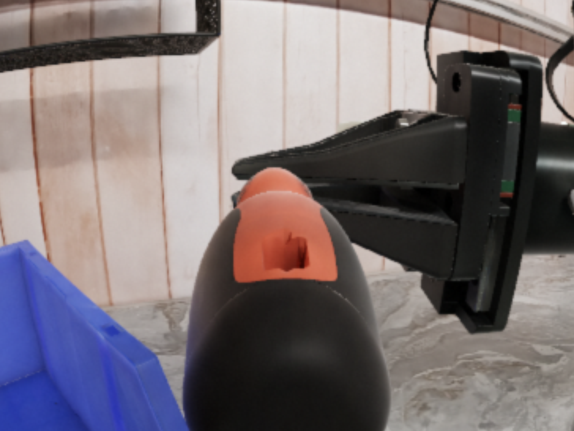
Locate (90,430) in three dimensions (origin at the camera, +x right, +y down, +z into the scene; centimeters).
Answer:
(-13.1, 14.0, 23.2)

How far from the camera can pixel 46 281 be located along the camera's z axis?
22.3 cm

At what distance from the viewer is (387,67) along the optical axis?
510 millimetres

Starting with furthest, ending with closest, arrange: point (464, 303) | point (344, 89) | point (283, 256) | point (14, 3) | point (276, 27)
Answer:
point (344, 89), point (276, 27), point (14, 3), point (464, 303), point (283, 256)

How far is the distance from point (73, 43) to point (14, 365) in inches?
9.88

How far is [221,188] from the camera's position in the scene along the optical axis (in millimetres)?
472

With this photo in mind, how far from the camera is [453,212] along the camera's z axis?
0.132 metres

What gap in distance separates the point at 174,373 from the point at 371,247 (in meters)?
0.242

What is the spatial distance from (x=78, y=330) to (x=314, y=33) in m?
0.413

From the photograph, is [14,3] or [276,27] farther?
[276,27]

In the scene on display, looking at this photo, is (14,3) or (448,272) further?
(14,3)

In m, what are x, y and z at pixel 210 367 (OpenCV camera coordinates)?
(-0.008, 0.015, 0.041)

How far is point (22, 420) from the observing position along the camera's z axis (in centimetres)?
23.3

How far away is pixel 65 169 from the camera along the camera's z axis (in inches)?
15.99

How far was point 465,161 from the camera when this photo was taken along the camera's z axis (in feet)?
0.397

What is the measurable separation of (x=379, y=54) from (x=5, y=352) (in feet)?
1.695

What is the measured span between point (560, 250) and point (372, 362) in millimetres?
144

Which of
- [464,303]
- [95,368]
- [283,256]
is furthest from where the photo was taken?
[95,368]

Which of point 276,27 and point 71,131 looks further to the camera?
point 276,27

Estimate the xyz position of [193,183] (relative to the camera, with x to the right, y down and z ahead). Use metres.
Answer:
(-0.104, -0.036, 0.460)

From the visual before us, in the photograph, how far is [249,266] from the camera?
0.050 metres

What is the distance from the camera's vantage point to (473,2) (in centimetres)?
46.9

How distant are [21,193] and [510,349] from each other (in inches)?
20.70
